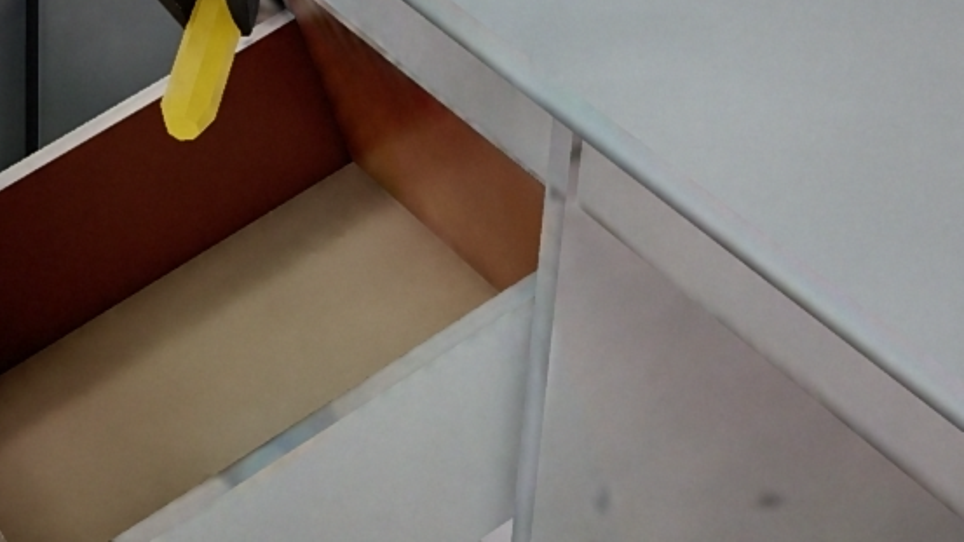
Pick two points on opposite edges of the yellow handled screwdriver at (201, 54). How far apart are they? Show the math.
True size ~ 2.0 cm
Opposite edges: (179, 47), (231, 64)
Size in pixels = sqrt((231 - 179)**2 + (64 - 47)**2) = 55 px
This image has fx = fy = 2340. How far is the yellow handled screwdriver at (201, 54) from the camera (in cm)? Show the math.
Distance = focal length * true size / size in pixels = 2340 * 2.0 / 55 = 85.1 cm
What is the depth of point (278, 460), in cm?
94.2
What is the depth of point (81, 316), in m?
1.209
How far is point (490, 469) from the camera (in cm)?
100.3
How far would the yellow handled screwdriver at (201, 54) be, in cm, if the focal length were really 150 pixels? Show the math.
Distance = focal length * true size / size in pixels = 150 * 2.0 / 55 = 5.5 cm
